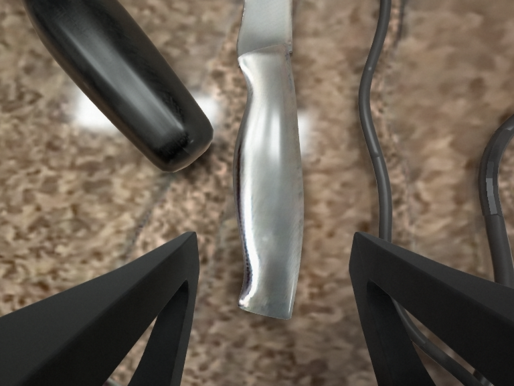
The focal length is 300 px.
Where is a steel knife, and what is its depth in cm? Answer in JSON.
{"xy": [275, 147], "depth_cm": 11.7}
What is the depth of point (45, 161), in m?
0.128
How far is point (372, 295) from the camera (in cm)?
7.9
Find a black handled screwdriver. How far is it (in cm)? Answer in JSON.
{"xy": [151, 122], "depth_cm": 10.0}
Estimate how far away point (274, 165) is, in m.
0.118
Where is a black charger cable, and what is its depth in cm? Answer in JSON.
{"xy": [383, 202], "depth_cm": 11.8}
